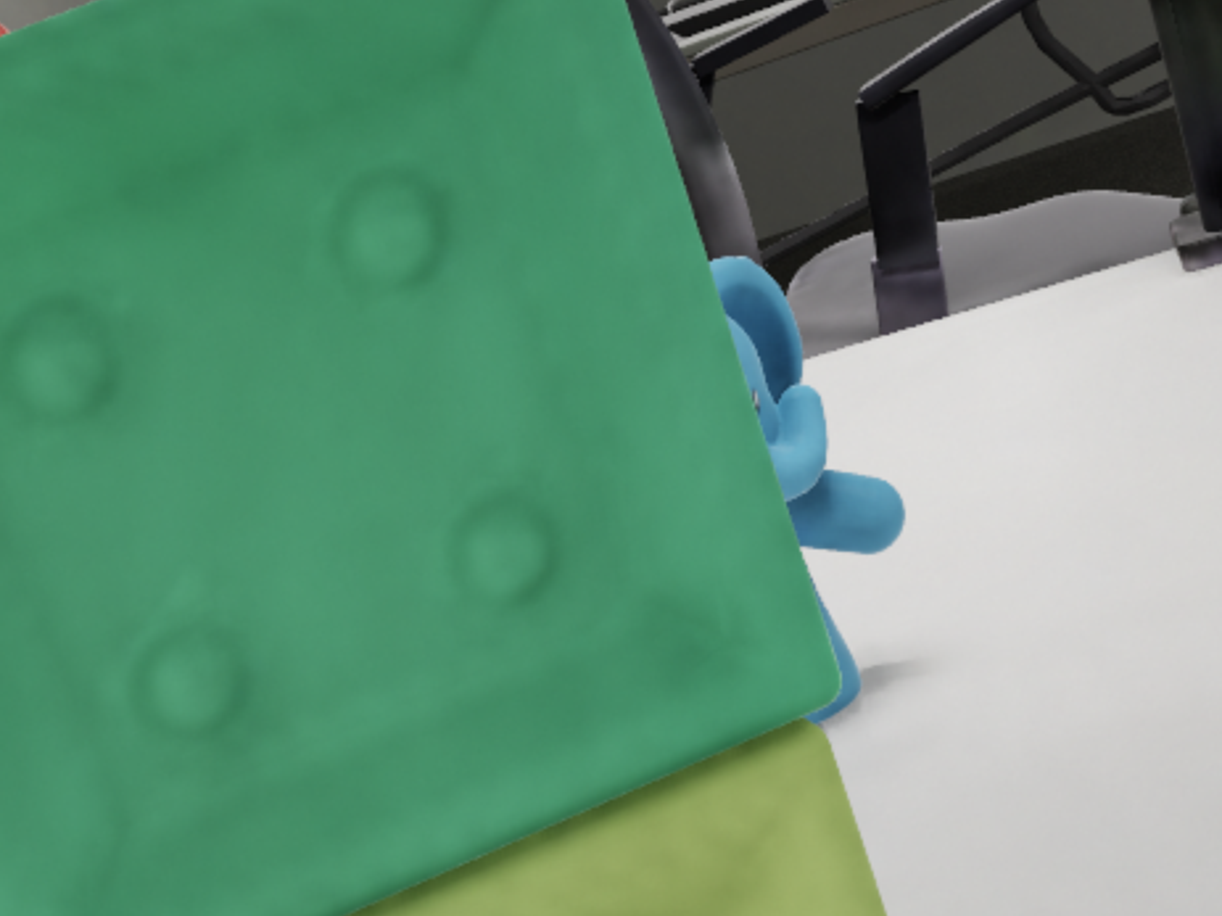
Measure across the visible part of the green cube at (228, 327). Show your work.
Real span ≈ 5.3 cm
Opposite edges: (87, 3), (461, 862)
Apparent span = √((461 - 87)² + (862 - 3)²) = 937 px
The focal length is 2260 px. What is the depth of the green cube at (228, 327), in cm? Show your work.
Distance = focal length × real span / apparent span = 2260 × 5.3 / 937 = 12.8 cm
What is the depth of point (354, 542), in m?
0.13
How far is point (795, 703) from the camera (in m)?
0.14
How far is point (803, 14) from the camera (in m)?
2.04
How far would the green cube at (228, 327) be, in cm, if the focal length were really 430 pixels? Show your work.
Distance = focal length × real span / apparent span = 430 × 5.3 / 937 = 2.4 cm
